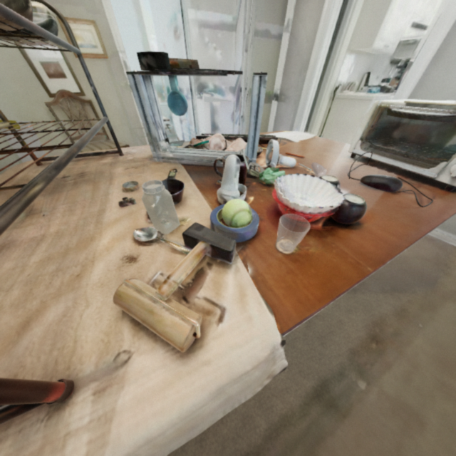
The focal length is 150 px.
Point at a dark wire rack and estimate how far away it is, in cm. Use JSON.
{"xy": [9, 214], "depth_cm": 14.6}
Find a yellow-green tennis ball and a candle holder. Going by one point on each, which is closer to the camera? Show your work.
Yellow-green tennis ball: at (235, 216), depth ≈ 30.6 cm
Candle holder: at (347, 216), depth ≈ 33.8 cm
Depths: 30.6 < 33.8
Answer: yellow-green tennis ball
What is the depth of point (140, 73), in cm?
45.9
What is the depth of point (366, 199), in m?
0.447
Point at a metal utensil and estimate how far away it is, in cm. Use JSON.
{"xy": [149, 231], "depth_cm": 32.7}
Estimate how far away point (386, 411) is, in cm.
65.4
